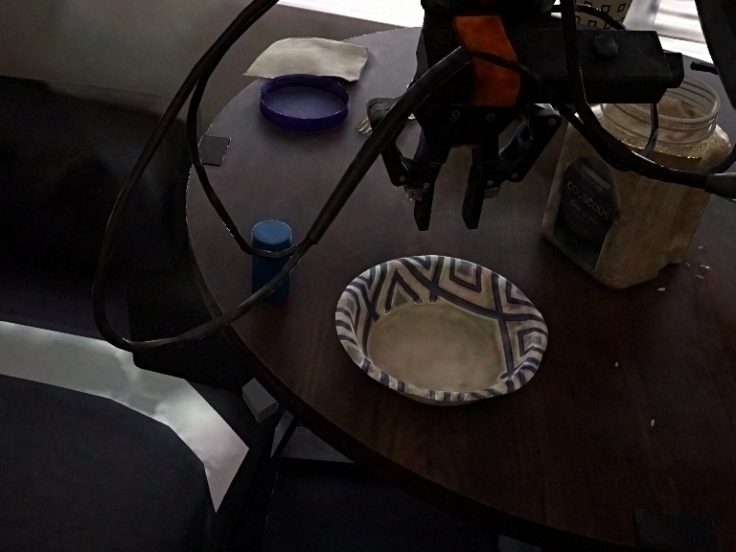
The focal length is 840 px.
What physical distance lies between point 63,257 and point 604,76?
1187 millimetres

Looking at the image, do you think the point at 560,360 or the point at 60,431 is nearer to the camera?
the point at 560,360

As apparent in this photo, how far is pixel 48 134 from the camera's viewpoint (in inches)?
55.23

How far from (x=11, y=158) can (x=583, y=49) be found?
3.728 feet

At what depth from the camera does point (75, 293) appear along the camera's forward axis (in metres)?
1.499

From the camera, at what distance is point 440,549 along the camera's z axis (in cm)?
97.6

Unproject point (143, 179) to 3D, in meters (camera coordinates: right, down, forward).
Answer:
(-0.358, -0.153, 1.343)

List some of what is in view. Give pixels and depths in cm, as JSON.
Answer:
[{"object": "white paper", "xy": [287, 52], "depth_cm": 95.9}, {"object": "purple lid", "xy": [298, 93], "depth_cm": 89.7}]

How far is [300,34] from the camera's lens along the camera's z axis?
62.51 inches

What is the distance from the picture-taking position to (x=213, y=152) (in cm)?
79.8

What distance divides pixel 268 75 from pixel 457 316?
1.340 feet

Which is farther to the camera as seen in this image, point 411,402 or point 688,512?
point 411,402

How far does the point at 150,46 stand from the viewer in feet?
5.499

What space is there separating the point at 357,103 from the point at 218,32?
82.7 centimetres

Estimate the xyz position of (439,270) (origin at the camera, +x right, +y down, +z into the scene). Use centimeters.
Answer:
(5.5, -0.4, 64.8)

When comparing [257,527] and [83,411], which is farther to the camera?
[257,527]

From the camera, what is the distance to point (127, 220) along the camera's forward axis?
138.0cm

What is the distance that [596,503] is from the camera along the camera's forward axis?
21.05 inches
